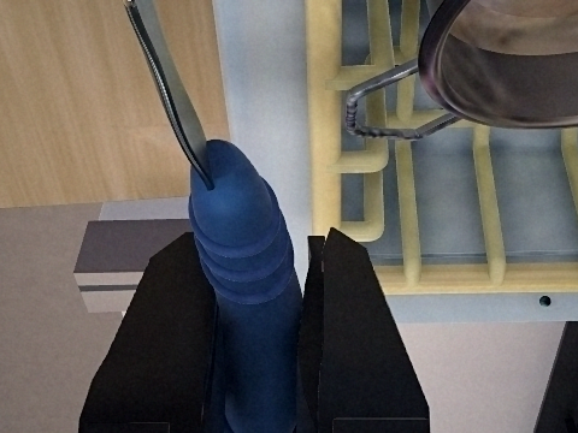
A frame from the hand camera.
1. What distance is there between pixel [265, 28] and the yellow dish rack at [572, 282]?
~12.1 cm
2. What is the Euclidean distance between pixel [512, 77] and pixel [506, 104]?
~1.0 cm
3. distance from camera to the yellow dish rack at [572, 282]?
~24.3 cm
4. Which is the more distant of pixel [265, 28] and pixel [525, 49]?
pixel [525, 49]
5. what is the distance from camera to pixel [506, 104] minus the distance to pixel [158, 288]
~9.1 cm
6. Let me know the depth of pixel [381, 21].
~21.3 cm
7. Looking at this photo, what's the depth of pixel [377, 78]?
~19.3 cm
